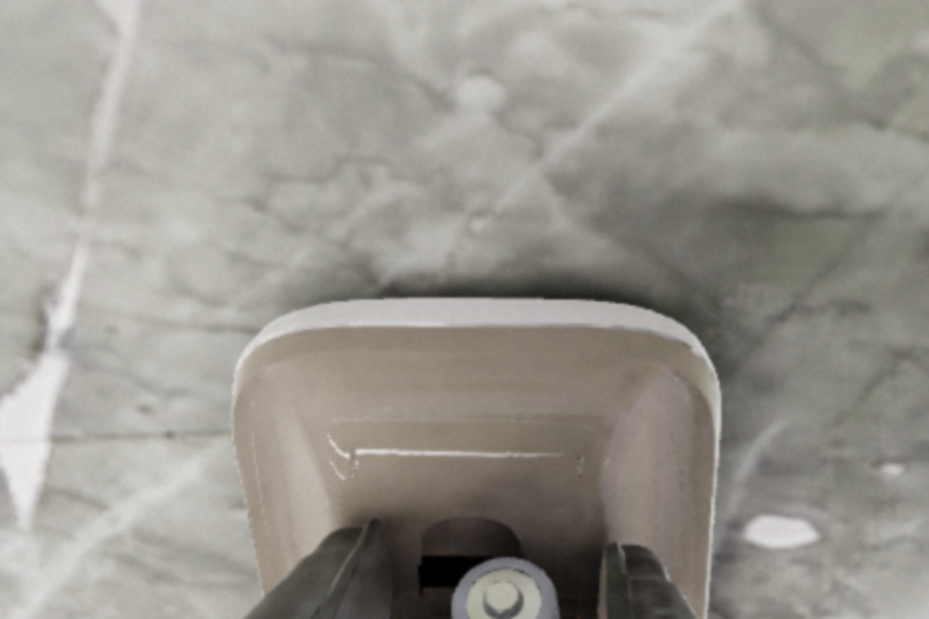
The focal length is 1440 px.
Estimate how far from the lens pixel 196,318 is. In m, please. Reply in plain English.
From the viewpoint of this photo, pixel 196,318 is 0.154 m away.
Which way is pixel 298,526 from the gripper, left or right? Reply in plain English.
The lateral correction needed for pixel 298,526 is to the left.
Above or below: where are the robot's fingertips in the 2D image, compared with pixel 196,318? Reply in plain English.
In the 2D image, the robot's fingertips are below pixel 196,318.
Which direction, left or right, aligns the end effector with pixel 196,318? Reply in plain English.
In this image, pixel 196,318 sits on the gripper's left.
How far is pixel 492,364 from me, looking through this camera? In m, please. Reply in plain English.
Pixel 492,364 lies at roughly 0.139 m from the camera.
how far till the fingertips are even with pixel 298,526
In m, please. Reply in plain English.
Depth-wise, along the approach, pixel 298,526 lies in front of the fingers by 0.007 m.
